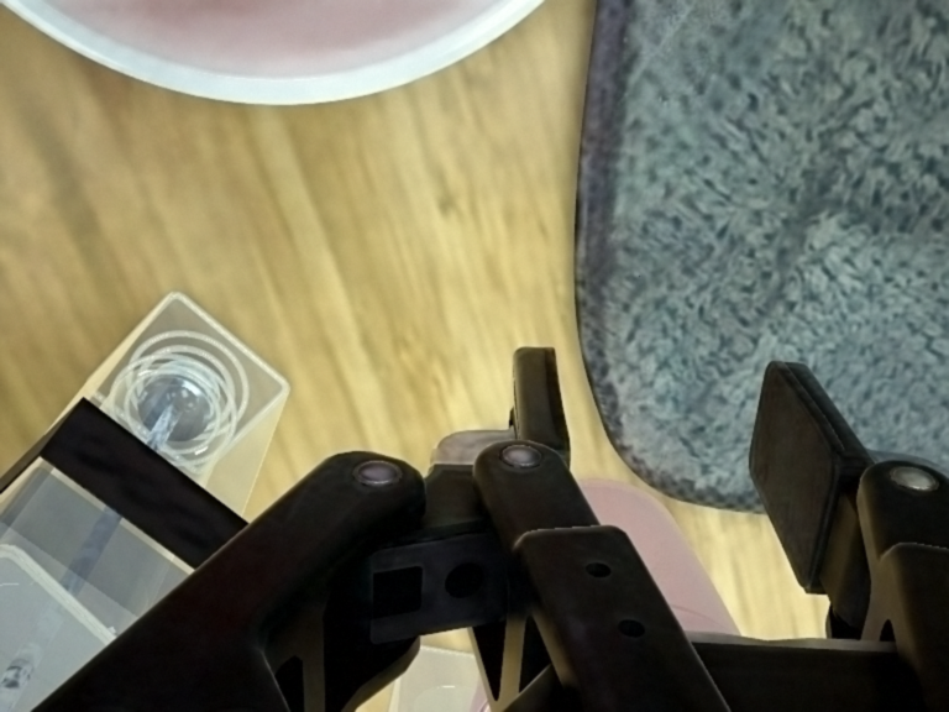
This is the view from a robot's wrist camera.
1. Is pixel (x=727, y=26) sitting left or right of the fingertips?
Right.
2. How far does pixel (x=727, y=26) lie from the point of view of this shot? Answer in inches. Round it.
About 9 inches.
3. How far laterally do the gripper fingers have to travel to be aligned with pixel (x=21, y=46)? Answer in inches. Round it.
Left: 6 inches.
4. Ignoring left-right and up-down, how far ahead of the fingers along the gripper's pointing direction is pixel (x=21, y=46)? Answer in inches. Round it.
About 4 inches.
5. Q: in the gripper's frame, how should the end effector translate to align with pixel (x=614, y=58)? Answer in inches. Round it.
Left: 0 inches, up: 2 inches.
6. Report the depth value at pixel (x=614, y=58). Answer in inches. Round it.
About 9 inches.
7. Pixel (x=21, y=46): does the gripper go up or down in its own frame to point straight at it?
Up.
